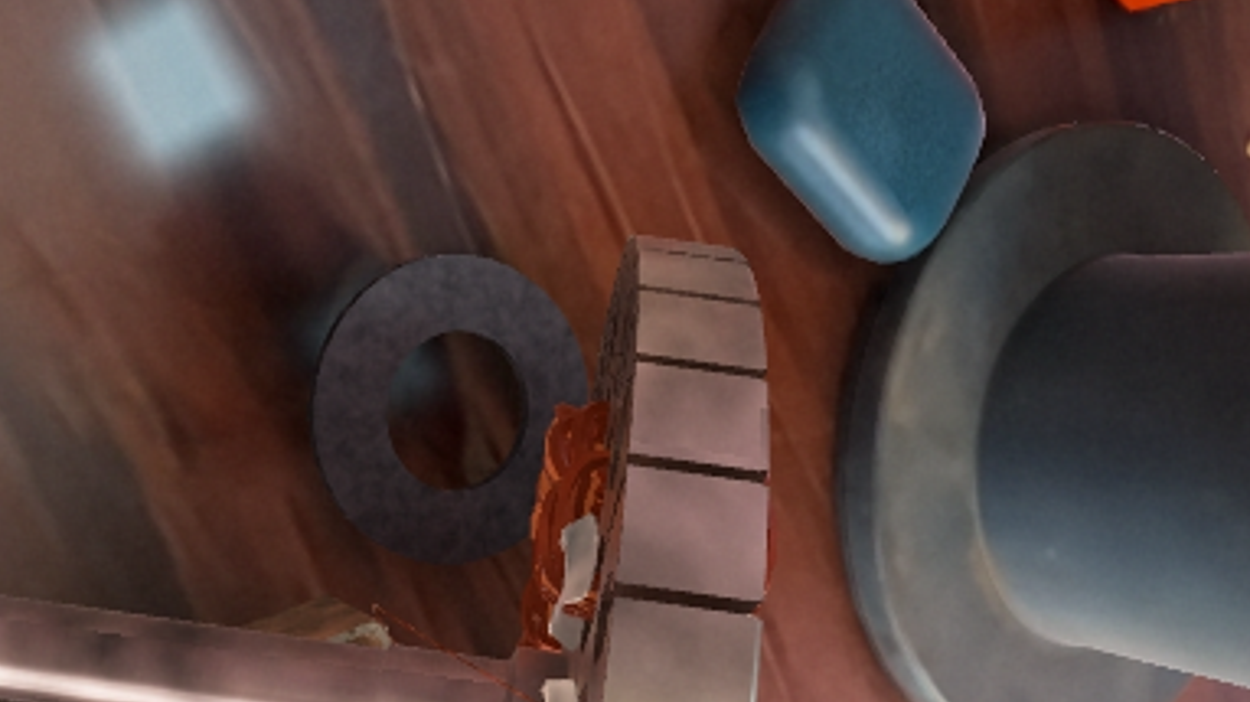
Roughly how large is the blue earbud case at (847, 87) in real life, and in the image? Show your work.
Actual span ≈ 5.0 cm
Edges: (775, 7), (953, 205)
Span in the image = √((953 - 775)² + (205 - 7)²) = 266 px
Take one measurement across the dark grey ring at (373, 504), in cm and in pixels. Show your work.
Actual span ≈ 5.1 cm
Edges: (379, 545), (501, 264)
Span in the image = √((501 - 379)² + (545 - 264)²) = 306 px
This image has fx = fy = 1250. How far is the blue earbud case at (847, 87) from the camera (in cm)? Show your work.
Distance from the camera = focal length · actual span / span in the image = 1250 · 5.0 / 266 = 23.5 cm
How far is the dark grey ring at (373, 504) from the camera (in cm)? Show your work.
Distance from the camera = focal length · actual span / span in the image = 1250 · 5.1 / 306 = 20.8 cm
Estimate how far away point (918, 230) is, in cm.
23.4
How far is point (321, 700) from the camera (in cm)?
15.9
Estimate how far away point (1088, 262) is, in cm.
27.6
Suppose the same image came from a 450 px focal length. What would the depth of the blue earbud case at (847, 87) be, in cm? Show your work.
Distance from the camera = focal length · actual span / span in the image = 450 · 5.0 / 266 = 8.5 cm
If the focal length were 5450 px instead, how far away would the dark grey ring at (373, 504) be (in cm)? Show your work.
Distance from the camera = focal length · actual span / span in the image = 5450 · 5.1 / 306 = 90.8 cm
